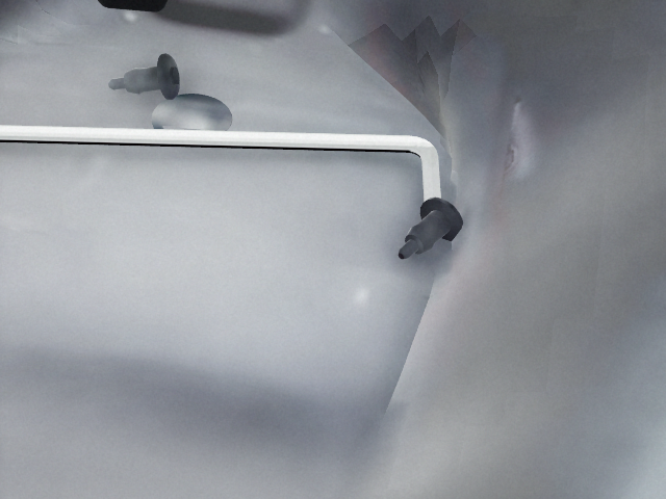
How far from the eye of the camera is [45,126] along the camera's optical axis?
0.374 m

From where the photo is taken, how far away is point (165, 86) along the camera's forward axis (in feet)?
1.255

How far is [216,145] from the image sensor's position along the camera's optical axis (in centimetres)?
37.4

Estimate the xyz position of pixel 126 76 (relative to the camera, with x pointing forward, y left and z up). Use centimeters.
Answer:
(38.7, 5.1, 4.3)

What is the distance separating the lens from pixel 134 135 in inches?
14.67

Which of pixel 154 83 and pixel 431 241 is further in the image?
pixel 154 83

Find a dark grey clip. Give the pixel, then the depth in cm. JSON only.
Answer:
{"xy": [162, 77], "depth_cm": 38.1}

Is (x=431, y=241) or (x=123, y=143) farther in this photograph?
(x=123, y=143)

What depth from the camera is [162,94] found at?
0.384m

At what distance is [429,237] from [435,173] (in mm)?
26

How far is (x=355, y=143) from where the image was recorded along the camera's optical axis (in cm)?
37.4

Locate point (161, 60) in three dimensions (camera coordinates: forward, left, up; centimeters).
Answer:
(38.2, 4.2, 4.6)

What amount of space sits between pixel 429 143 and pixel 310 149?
0.029 metres

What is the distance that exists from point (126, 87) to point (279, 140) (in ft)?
0.143

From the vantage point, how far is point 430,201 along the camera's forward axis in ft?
1.155

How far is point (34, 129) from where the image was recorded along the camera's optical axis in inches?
14.66
